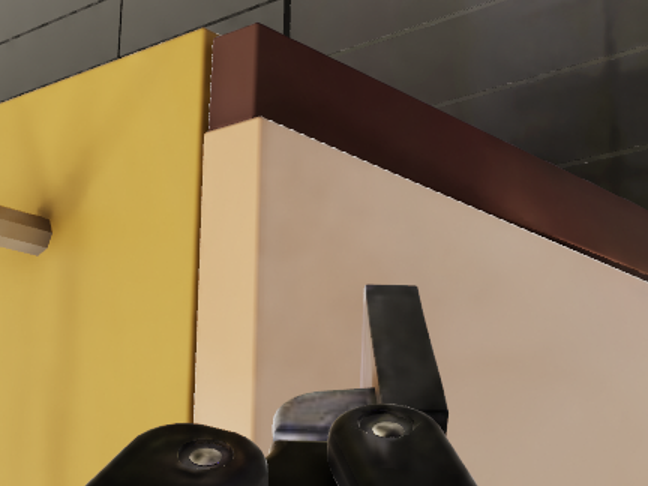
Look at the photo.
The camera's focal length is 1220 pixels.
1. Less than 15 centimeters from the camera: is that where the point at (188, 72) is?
No
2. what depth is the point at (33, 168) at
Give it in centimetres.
30.2 centimeters
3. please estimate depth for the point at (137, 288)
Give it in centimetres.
26.7 centimeters
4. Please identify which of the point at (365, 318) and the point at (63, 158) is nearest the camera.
The point at (365, 318)
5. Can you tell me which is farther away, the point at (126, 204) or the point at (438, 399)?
The point at (126, 204)
